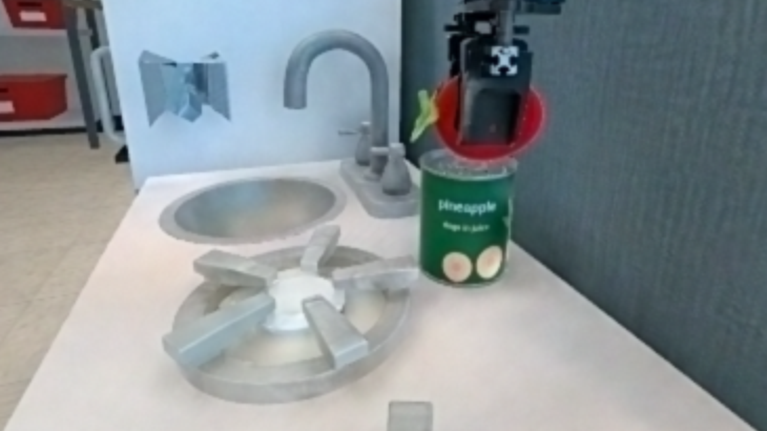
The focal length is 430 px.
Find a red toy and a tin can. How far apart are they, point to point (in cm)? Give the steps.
Red toy: at (438, 108), depth ≈ 21.5 cm
Tin can: at (461, 186), depth ≈ 26.8 cm
Offset across the image ≈ 4.5 cm
Depth offset = 26.8 − 21.5 = 5.3 cm
Total distance = √(offset across the image² + depth offset²) = √(4.5² + 5.3²) = 7.0 cm
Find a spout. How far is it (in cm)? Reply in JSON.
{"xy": [291, 85], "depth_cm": 38.3}
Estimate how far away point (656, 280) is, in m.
0.244
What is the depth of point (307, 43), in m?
0.381
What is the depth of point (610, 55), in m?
0.263
